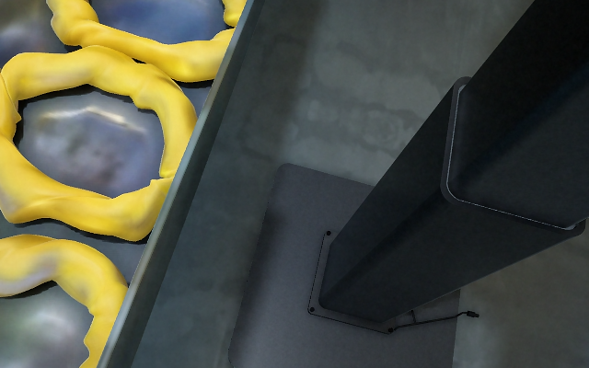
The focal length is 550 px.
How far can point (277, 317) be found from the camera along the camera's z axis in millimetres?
1184

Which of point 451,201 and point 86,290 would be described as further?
point 451,201

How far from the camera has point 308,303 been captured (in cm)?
120.6

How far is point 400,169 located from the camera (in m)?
0.759

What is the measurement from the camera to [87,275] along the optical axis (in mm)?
133

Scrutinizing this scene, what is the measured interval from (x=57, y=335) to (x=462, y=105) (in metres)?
0.534

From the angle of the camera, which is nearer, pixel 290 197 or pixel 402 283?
pixel 402 283

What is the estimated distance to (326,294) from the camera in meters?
1.120

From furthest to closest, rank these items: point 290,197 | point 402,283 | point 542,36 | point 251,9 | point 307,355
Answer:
point 290,197, point 307,355, point 402,283, point 542,36, point 251,9

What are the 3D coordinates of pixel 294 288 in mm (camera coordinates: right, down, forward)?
(1, 232, 1213)

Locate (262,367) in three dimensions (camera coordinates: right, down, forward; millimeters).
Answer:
(-66, 384, 1143)

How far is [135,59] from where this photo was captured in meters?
0.165

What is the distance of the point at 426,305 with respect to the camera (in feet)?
4.074

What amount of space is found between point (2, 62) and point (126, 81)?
0.038m

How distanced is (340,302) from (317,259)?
0.164 m

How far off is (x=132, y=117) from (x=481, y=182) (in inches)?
16.88

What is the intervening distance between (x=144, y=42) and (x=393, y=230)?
0.588 metres

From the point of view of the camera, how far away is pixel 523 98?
442 millimetres

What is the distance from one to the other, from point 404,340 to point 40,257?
3.820 ft

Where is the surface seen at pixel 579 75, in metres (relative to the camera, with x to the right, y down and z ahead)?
(0.193, -0.073, 0.369)

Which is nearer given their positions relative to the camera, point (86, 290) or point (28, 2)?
point (86, 290)

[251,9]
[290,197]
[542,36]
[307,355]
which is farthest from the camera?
[290,197]

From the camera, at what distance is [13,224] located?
14.2 cm
